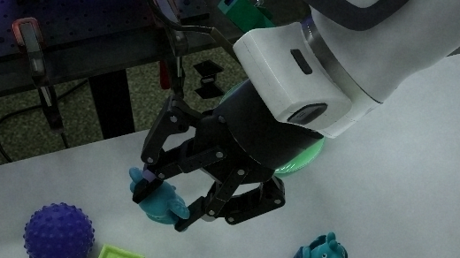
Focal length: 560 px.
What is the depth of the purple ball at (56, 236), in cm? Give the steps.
Real span ≈ 8.3 cm
Endpoints: (24, 228), (92, 245)
Span in the image = √((92 - 24)² + (245 - 228)²) = 70 px
Depth = focal length · real span / span in the image = 560 · 8.3 / 70 = 66.4 cm
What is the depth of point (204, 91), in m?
0.939
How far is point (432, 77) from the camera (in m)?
0.915
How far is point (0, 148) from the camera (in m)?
1.461
